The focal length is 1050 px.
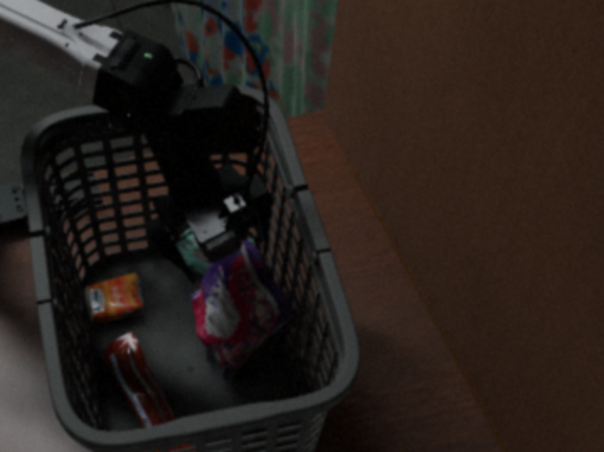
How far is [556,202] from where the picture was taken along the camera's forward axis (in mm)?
1031

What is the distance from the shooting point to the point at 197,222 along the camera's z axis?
111.8cm

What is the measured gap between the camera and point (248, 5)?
78.18 inches

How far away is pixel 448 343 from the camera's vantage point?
4.455ft

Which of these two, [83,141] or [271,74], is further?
[271,74]

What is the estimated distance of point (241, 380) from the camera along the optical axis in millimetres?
1292

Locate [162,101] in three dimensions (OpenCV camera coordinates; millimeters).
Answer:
(-148, -132, 1108)

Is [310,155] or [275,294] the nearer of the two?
[275,294]

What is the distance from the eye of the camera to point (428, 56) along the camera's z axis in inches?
48.09

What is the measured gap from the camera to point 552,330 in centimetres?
109.7

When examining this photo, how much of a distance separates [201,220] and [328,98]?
0.515 meters

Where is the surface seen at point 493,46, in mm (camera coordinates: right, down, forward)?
(194, -182, 1073)

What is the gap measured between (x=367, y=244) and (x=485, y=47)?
0.440 m

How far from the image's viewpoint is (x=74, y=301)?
1247mm

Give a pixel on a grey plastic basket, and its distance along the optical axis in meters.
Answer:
[248,424], 0.972 meters

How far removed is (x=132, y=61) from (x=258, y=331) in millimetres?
345

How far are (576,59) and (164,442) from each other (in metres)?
0.507

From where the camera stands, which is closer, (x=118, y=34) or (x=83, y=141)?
(x=118, y=34)
